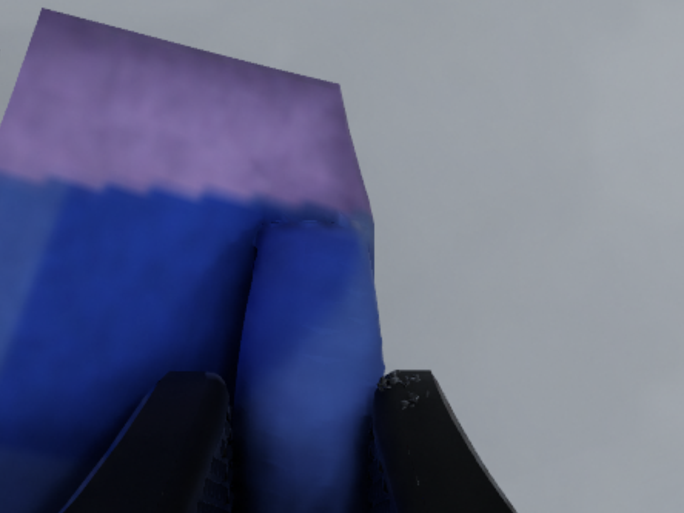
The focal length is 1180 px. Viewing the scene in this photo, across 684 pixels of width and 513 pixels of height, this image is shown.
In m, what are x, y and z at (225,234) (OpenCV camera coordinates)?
(-0.011, -0.002, 0.108)

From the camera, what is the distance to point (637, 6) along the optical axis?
0.291 metres

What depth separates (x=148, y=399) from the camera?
93mm

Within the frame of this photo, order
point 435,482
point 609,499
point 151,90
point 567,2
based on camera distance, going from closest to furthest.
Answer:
1. point 435,482
2. point 151,90
3. point 609,499
4. point 567,2

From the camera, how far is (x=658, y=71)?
288mm

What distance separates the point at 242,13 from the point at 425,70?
0.142 feet

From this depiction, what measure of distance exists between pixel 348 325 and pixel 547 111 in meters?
0.187

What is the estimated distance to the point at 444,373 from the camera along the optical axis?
0.814 feet

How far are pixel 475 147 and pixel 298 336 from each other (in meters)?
0.175

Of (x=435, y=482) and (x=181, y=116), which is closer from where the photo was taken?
(x=435, y=482)

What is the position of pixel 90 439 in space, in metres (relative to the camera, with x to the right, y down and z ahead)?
(-0.021, 0.016, 0.100)

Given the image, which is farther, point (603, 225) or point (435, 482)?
point (603, 225)

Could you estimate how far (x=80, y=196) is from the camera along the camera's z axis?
9.9 centimetres

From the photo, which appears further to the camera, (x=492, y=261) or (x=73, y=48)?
(x=492, y=261)

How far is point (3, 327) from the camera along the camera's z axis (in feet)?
0.314

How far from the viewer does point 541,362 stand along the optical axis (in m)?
0.256

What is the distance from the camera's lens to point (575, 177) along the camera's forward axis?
10.70 inches

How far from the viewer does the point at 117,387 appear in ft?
0.334

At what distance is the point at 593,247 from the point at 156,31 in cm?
10.9

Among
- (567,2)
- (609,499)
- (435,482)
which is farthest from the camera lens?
(567,2)

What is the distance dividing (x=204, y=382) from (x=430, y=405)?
19 mm

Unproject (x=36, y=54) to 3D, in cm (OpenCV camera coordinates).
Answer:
(-2.5, -1.7, 9.8)

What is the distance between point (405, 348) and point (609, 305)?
51 millimetres
